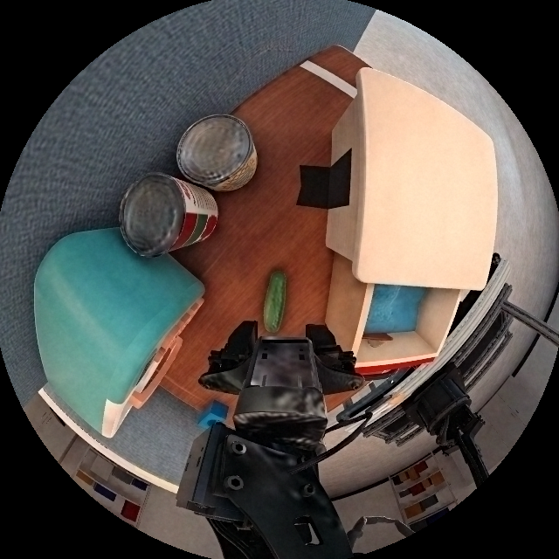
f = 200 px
viewer distance to point x=369, y=316: 7.4 inches
larger camera distance the green toy cucumber located at x=274, y=293 or the short tin can located at x=224, y=161: the green toy cucumber
3D dist the green toy cucumber located at x=274, y=293 to point x=342, y=189: 4.7 inches
point x=342, y=189 depth (from camera): 5.7 inches
point x=248, y=113 depth value: 6.3 inches
